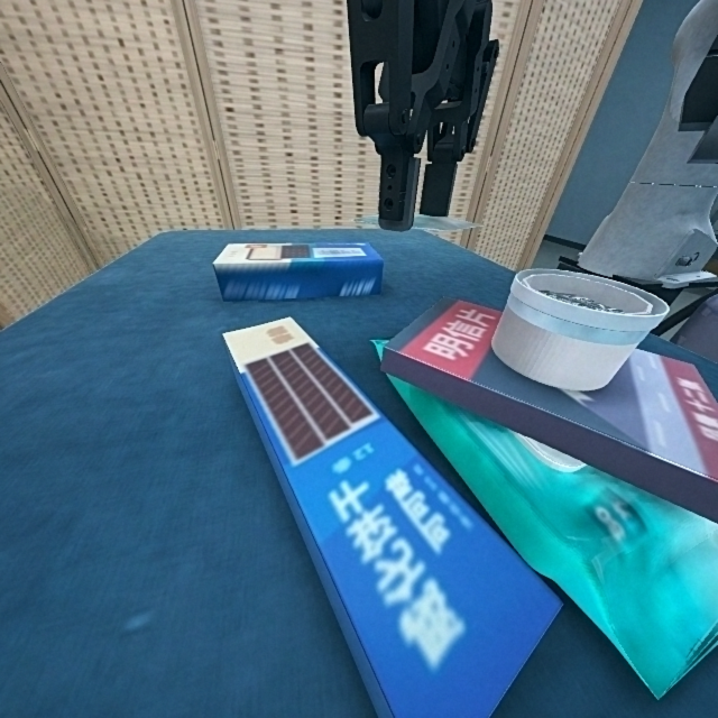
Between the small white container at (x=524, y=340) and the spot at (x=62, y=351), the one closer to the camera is the small white container at (x=524, y=340).
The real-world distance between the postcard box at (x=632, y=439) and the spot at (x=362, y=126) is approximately 7.1 in.
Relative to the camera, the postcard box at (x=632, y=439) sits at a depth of 4.0 in.
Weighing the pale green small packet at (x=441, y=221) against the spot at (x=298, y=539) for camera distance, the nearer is the spot at (x=298, y=539).
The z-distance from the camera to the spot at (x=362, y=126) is 5.1 in.
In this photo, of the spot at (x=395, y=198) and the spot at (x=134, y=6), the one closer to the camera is the spot at (x=395, y=198).
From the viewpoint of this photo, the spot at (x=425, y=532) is 3.6 in away.
